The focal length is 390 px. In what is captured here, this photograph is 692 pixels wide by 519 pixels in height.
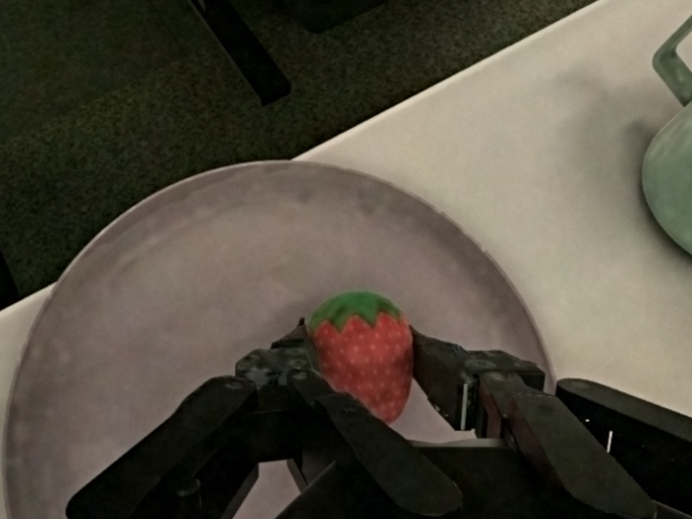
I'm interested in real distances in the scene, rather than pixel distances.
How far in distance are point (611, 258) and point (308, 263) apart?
17.8 centimetres

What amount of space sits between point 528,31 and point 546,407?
4.244 ft

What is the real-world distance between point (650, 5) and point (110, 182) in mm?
907

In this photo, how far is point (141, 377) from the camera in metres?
0.191

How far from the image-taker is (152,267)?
0.696 feet

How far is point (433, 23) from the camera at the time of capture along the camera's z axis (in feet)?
3.686

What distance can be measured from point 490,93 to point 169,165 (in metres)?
0.781

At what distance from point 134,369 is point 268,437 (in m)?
0.131

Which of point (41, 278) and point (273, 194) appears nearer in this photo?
point (273, 194)

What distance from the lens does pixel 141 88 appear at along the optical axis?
936mm

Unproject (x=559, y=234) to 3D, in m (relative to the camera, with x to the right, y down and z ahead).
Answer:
(0.123, -0.013, 0.263)

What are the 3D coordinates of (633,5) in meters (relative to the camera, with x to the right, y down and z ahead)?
(0.199, -0.180, 0.337)

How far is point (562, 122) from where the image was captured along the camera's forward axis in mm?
292

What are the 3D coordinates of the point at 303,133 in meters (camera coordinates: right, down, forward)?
(-0.112, -0.297, 0.955)

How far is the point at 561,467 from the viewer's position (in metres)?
0.066

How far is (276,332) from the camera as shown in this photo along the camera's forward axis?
0.690 ft

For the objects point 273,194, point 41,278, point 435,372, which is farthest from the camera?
point 41,278

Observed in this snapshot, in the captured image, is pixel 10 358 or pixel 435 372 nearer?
pixel 435 372

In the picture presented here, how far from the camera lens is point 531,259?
25.4cm

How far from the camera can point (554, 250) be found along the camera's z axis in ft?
0.847

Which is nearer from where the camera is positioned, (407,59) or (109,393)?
(109,393)

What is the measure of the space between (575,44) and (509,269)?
7.12 inches

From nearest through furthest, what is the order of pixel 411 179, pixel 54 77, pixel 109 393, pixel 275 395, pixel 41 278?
pixel 275 395 < pixel 109 393 < pixel 411 179 < pixel 41 278 < pixel 54 77
